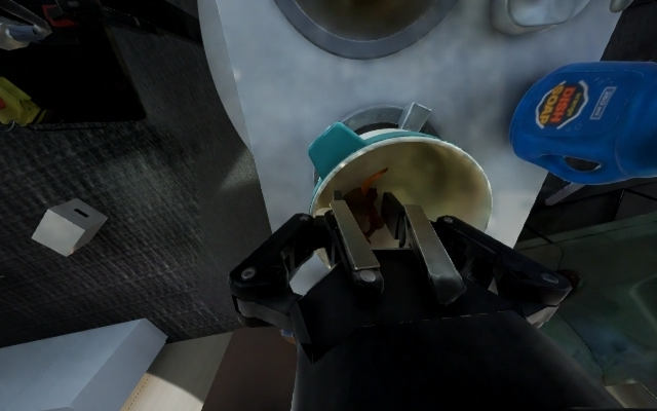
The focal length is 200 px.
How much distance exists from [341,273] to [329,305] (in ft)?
0.053

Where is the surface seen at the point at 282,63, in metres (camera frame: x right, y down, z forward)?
(-0.038, -0.118, 0.169)

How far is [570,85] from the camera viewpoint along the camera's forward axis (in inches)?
5.48

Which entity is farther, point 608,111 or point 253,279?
point 608,111

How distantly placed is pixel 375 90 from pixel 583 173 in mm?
162

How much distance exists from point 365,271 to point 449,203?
141mm

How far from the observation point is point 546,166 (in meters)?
0.166

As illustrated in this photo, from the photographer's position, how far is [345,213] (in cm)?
11.0

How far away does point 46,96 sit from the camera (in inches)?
18.06

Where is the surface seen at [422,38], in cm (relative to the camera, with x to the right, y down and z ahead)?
(7.4, -13.1, 16.0)

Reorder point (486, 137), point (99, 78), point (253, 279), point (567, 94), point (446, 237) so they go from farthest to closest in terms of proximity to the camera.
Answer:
point (99, 78) > point (486, 137) > point (567, 94) > point (446, 237) > point (253, 279)

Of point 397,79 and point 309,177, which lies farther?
point 309,177

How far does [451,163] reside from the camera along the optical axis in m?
0.155

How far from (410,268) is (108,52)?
0.686 metres

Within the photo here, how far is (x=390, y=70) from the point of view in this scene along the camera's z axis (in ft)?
0.558

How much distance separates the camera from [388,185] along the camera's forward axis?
0.189m

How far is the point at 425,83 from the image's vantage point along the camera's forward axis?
174 millimetres
